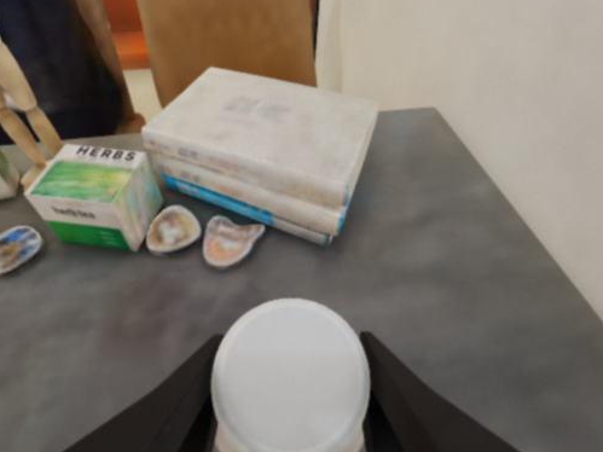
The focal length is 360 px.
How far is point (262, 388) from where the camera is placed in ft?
0.28

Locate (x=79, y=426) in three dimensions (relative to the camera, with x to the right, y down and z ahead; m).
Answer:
(-0.171, 0.154, 0.271)

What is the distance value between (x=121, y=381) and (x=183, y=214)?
180 millimetres

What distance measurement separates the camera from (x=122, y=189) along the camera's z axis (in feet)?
1.09

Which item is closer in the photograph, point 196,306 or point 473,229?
point 196,306

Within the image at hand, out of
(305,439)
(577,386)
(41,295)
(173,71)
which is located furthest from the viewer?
(173,71)

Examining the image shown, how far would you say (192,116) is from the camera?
40.1 cm

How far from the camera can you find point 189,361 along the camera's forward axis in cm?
8.6

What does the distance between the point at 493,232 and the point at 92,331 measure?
16.91 inches

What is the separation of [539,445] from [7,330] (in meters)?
0.46

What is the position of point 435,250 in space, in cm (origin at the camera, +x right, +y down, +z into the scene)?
(14.7, 2.7, 39.4)

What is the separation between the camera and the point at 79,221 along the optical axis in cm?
34.5

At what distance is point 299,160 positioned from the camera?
361 millimetres

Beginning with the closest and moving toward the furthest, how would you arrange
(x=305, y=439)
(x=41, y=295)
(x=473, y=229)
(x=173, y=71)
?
(x=305, y=439), (x=41, y=295), (x=473, y=229), (x=173, y=71)

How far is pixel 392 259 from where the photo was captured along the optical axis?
38.4 centimetres

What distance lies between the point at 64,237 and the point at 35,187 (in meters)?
0.06

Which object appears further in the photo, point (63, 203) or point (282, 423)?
point (63, 203)

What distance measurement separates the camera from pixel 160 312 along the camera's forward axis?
1.095ft

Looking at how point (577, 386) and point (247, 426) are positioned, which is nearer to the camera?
point (247, 426)

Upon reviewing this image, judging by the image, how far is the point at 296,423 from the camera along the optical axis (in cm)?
8.1

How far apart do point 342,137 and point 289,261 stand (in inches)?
5.71

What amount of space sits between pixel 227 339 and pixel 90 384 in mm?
273

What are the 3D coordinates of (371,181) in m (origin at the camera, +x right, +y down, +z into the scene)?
(0.090, -0.056, 0.460)
